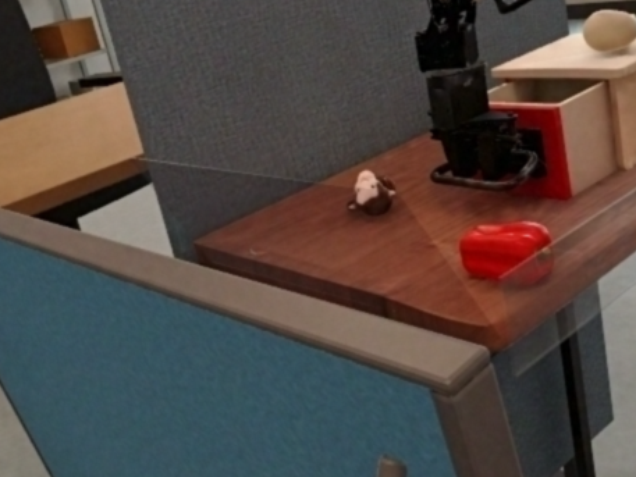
Q1. Please tell me the depth of the wooden drawer box at (x=633, y=130) as seen from the camera. Tell me briefly.
A1. Depth: 82.7 cm.

Q2. Tell me the distance from the camera to the spot at pixel (x=622, y=155). Tell me briefly.
A2. I'd say 82.2 cm.

Q3. which one is more distant the spot at pixel (x=185, y=276) or the spot at pixel (x=423, y=180)
Tell me briefly.
A3. the spot at pixel (x=423, y=180)

Q4. Taking the spot at pixel (x=160, y=7) as the reference, how far behind it is the spot at pixel (x=107, y=191) in depth? Tell me briefly.
A4. Estimated 140.8 cm.

